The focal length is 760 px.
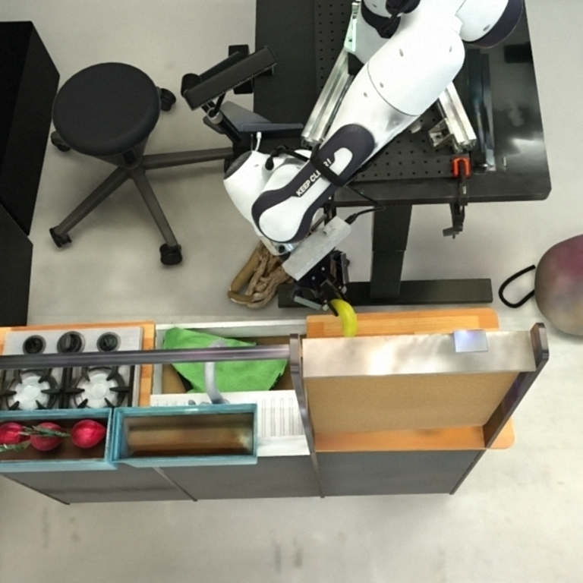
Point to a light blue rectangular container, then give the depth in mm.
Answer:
[133, 432], 1428 mm

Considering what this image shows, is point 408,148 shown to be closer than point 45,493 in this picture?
Yes

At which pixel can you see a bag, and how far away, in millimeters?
(566, 294), 2061 millimeters

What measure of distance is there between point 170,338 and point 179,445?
0.291m

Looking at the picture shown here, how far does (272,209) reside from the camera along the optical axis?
47.12 inches

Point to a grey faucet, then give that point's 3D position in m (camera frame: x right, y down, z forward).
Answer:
(209, 376), at (-0.145, 0.151, 1.349)

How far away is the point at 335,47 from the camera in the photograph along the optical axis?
66.43 inches

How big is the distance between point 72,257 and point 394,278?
3.279 feet

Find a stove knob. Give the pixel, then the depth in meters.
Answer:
(71, 342), 1.591 meters

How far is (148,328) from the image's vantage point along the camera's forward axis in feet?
5.331

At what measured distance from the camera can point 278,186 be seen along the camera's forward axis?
121.1cm

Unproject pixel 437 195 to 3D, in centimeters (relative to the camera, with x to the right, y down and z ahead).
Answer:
(29.3, -19.2, 153.1)

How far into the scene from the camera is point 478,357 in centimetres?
106.2

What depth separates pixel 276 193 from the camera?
118.9cm

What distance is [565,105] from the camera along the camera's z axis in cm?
246.0

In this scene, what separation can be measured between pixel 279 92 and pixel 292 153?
46.9cm

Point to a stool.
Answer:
(99, 98)

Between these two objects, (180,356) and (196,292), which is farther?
(196,292)

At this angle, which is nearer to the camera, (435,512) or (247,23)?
(435,512)

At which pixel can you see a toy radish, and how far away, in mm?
(82,432), 1372 mm

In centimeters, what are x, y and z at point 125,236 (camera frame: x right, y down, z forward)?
(-51.6, -17.1, 237.7)

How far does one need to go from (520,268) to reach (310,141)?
37.77 inches

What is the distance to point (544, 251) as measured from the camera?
7.403 feet
